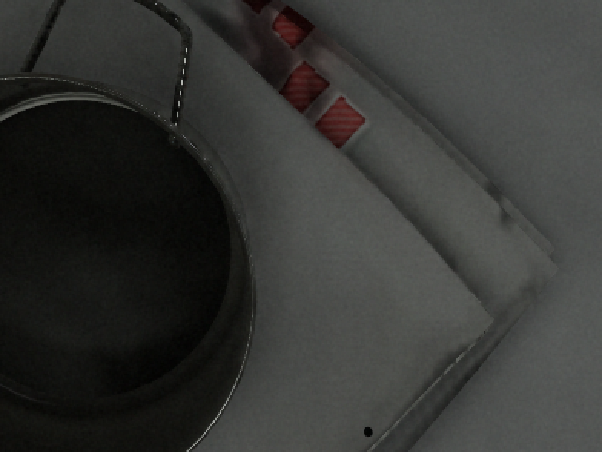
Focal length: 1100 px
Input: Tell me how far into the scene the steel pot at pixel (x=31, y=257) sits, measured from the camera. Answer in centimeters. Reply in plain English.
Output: From where the picture was taken, the steel pot at pixel (x=31, y=257) is about 28.7 centimeters away.
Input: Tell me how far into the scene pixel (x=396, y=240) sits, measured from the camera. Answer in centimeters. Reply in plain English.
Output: From where the picture was taken, pixel (x=396, y=240) is about 28.9 centimeters away.
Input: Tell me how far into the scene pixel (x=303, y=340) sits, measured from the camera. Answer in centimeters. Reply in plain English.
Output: From where the picture was taken, pixel (x=303, y=340) is about 29.1 centimeters away.
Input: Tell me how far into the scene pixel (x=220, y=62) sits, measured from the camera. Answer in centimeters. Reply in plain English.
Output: From where the picture was taken, pixel (x=220, y=62) is about 27.9 centimeters away.
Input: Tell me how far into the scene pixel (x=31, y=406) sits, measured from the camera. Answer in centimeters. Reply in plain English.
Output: From where the picture was taken, pixel (x=31, y=406) is about 29.0 centimeters away.
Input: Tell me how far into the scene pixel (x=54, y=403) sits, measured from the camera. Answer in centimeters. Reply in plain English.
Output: From where the picture was taken, pixel (x=54, y=403) is about 29.2 centimeters away.
